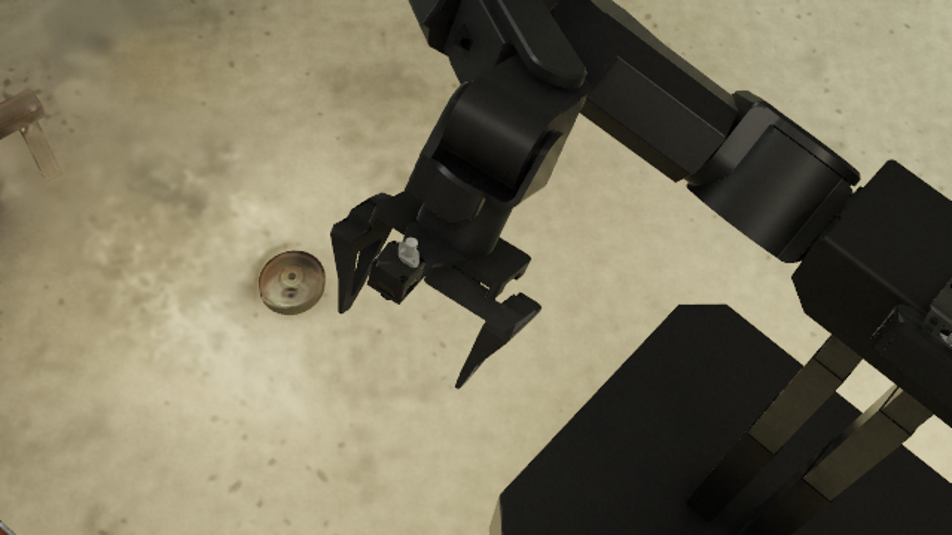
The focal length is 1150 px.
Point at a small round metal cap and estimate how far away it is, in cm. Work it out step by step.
Position in the image: (281, 275)
Edges: (258, 282), (325, 282)
Span in the image = 325 − 258 = 67 px
Physical span ≈ 12.9 cm
Depth = focal length × physical span ÷ span in the image = 1150 × 12.9 ÷ 67 = 221.4 cm
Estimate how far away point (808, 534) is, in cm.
187.4
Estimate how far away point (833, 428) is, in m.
1.962
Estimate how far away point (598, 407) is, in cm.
194.8
